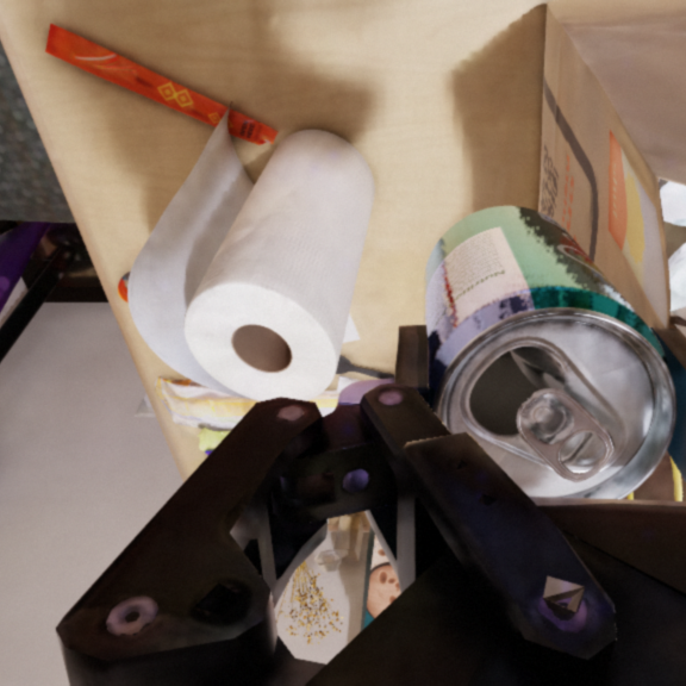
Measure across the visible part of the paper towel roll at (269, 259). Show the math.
Real span ≈ 15.8 cm
Edge pixels: (156, 224), (354, 287)
Span in the image = √((354 - 156)² + (287 - 224)²) = 208 px
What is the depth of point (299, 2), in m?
0.565
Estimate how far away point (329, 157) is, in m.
0.593
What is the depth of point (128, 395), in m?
1.391
